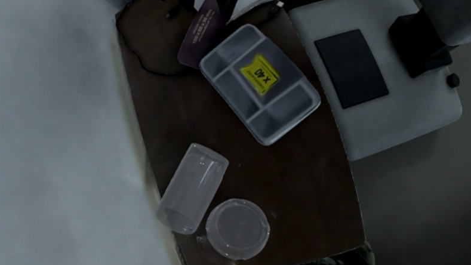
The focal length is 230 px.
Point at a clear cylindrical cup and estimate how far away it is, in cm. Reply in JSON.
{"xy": [184, 218], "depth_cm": 31.7}
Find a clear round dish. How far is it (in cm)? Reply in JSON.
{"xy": [246, 235], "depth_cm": 35.1}
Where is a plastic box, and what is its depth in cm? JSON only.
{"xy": [239, 79], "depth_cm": 26.4}
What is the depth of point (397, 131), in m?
0.47
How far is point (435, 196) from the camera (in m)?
0.58
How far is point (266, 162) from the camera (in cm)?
34.3
